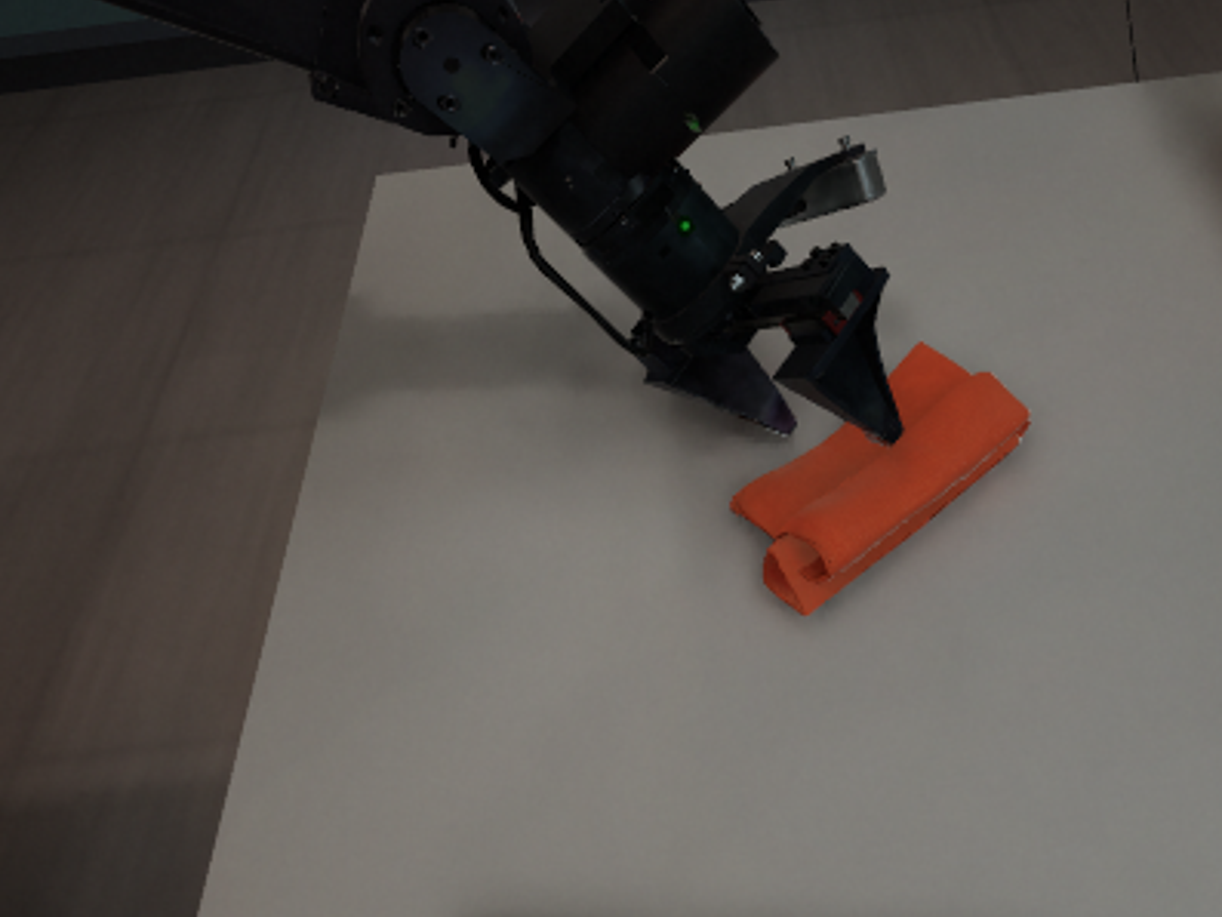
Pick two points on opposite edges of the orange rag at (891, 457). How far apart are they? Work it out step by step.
True span ≈ 16.2 cm
Edge pixels: (763, 564), (993, 374)
Span in the image = √((993 - 763)² + (564 - 374)²) = 298 px
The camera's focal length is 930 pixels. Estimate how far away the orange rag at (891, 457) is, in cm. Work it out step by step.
Distance from the camera = focal length × true span / span in the image = 930 × 16.2 / 298 = 50.6 cm
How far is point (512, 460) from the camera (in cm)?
53.1
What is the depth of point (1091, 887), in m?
0.372
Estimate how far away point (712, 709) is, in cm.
43.0
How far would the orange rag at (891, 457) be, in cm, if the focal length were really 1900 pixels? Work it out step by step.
Distance from the camera = focal length × true span / span in the image = 1900 × 16.2 / 298 = 103.3 cm
